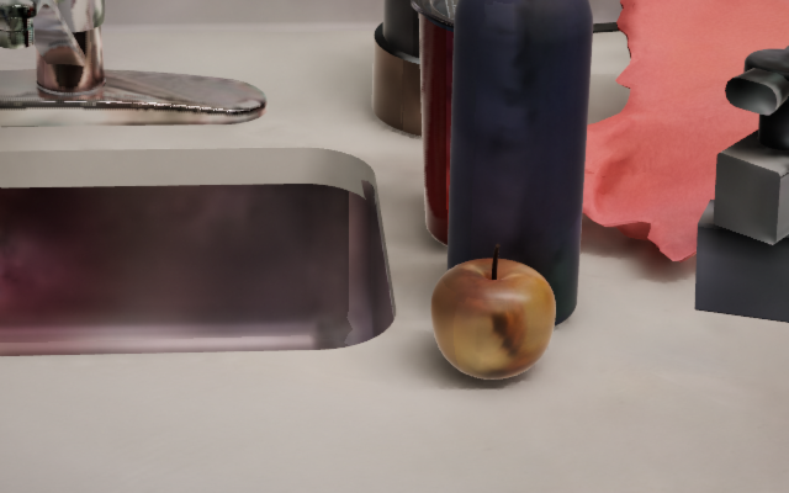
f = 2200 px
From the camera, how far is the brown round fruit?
Approx. 111.6 cm
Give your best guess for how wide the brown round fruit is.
Approx. 6.6 cm
